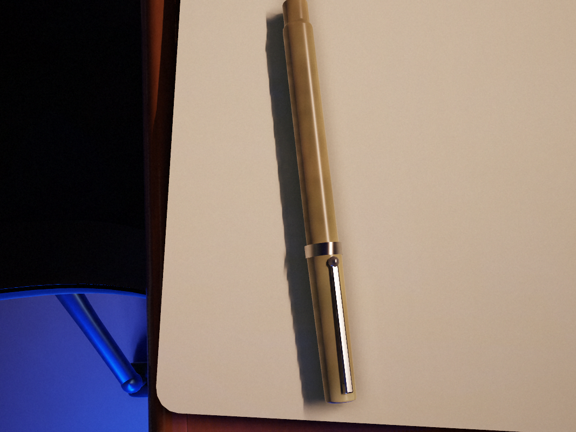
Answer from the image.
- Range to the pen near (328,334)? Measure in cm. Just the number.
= 18.9
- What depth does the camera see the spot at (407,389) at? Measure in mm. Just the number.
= 196
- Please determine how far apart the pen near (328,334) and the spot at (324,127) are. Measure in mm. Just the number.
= 69
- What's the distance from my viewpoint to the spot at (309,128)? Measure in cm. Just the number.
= 20.0
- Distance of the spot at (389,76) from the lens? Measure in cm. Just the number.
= 21.3
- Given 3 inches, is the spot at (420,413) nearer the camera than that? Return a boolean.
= False
